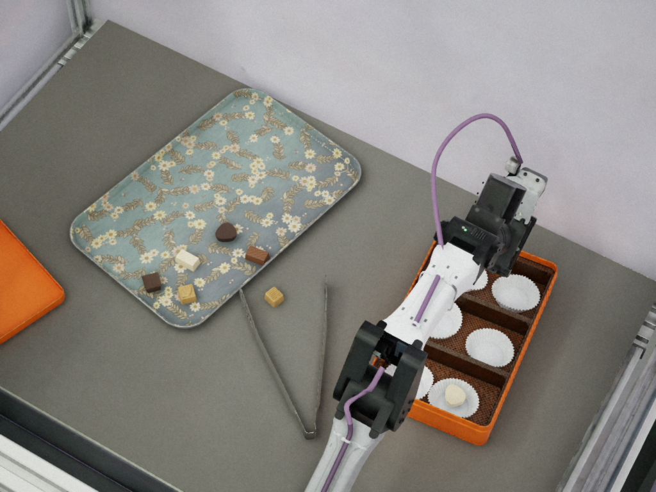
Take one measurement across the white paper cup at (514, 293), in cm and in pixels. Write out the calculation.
Actual span ≈ 7.0 cm
Edge pixels: (495, 299), (537, 286)
Apparent span = sqrt((537 - 495)^2 + (299 - 286)^2) = 44 px
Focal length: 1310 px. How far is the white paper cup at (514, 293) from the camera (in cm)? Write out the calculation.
Distance = focal length * actual span / apparent span = 1310 * 7.0 / 44 = 208.4 cm
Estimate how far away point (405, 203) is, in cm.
220.6
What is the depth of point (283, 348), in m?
2.04
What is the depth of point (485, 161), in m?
2.15
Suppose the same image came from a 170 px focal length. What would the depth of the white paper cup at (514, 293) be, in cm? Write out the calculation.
Distance = focal length * actual span / apparent span = 170 * 7.0 / 44 = 27.0 cm
